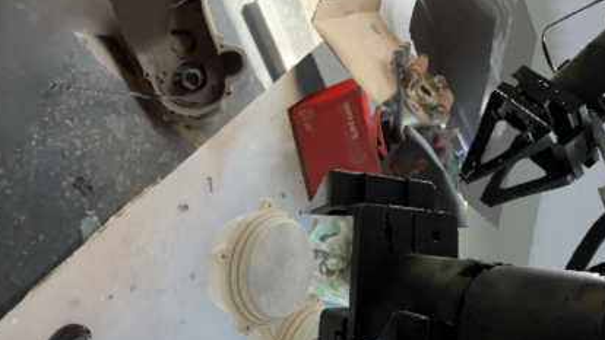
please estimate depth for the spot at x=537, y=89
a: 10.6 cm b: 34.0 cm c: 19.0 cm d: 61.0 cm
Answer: b
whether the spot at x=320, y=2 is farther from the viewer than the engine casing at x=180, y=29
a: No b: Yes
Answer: a
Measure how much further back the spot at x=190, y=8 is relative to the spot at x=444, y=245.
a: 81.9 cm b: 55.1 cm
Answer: b
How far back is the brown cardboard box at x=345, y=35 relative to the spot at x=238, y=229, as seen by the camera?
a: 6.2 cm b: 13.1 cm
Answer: b
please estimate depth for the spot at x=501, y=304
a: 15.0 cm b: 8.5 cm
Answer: a
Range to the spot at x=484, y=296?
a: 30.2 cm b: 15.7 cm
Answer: b
